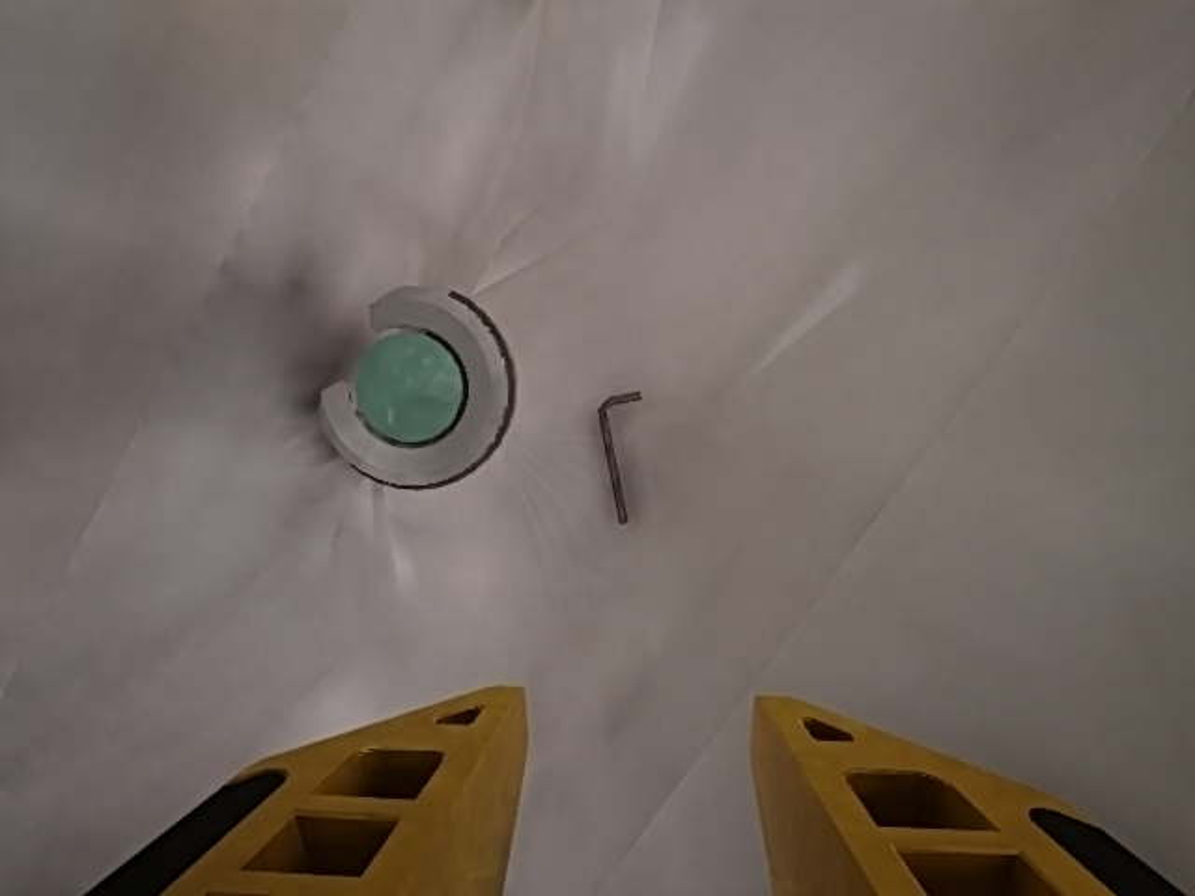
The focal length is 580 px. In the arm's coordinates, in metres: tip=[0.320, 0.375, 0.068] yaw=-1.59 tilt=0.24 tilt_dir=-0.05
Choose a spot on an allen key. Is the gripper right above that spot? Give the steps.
Allen key: pixel (617, 478)
Spot straight below the gripper: (631, 543)
Offset right in the picture ~ -0.004 m
Offset up in the picture ~ 0.021 m
Picture right, in the arm's axes = (cos(yaw), sin(yaw)) = (cos(-1.59), sin(-1.59)) = (-0.019, -1.000)
Picture up, in the arm's axes = (-sin(yaw), cos(yaw)) = (1.000, -0.019)
Move = offset right * picture right + offset up * picture up = -0.004 * (-0.019, -1.000) + 0.021 * (1.000, -0.019) = (0.021, 0.004) m
Goal = tip + move = (0.320, 0.375) + (0.021, 0.004) = (0.341, 0.379) m
Length of the move = sqrt(0.021**2 + 0.004**2) = 0.021 m
Lined up (within 0.02 m)? 0.021 >= 0.02, so no
